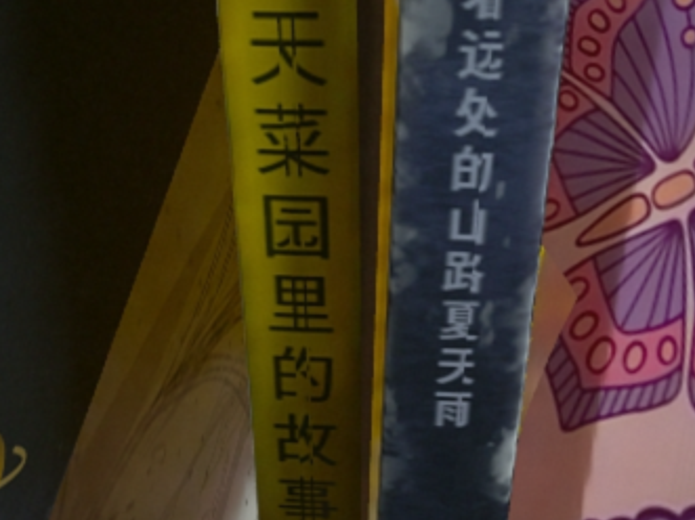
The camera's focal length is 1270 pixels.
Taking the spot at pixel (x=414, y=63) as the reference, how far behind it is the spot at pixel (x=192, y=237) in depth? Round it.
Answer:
5 inches
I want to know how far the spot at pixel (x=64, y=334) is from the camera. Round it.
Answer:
5 inches
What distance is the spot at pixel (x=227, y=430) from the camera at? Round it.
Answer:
10 inches
